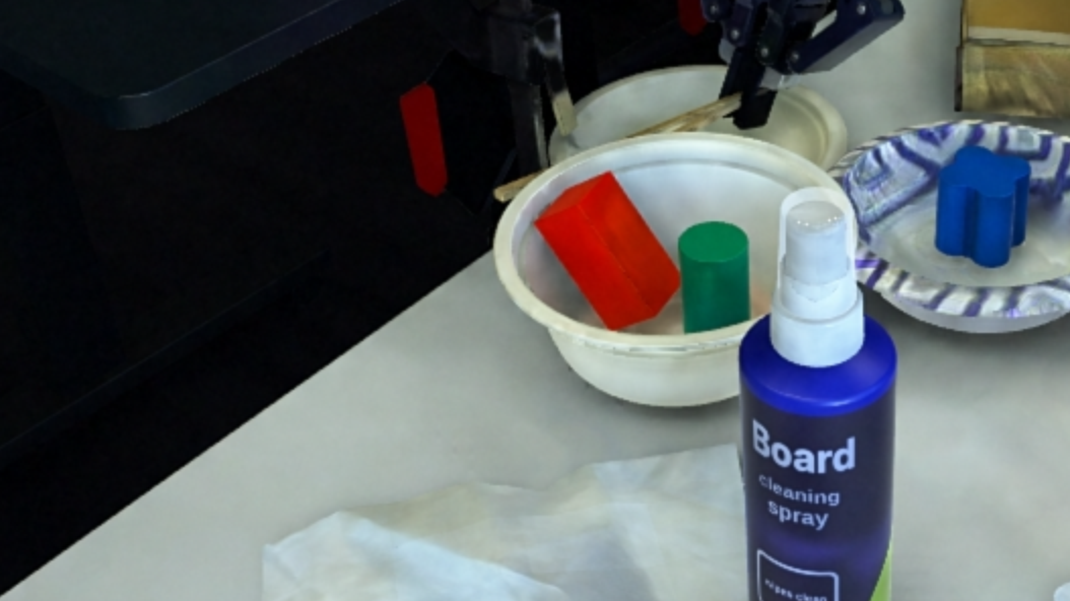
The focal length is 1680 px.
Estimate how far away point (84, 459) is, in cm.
180.9
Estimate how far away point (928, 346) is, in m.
0.729
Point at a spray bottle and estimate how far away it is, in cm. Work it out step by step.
Location: (835, 476)
Edge pixels: (745, 495), (892, 495)
Apparent size = 892 − 745 = 147 px
True size ≈ 4.7 cm
Depth = focal length × true size ÷ apparent size = 1680 × 4.7 ÷ 147 = 53.7 cm
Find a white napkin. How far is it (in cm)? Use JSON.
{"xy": [514, 565], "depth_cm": 60.8}
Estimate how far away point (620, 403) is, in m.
0.709
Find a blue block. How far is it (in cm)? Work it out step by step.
Location: (965, 195)
Edge pixels: (977, 263), (986, 148)
Apparent size = √((986 − 977)² + (263 − 148)²) = 115 px
True size ≈ 5.4 cm
Depth = focal length × true size ÷ apparent size = 1680 × 5.4 ÷ 115 = 78.9 cm
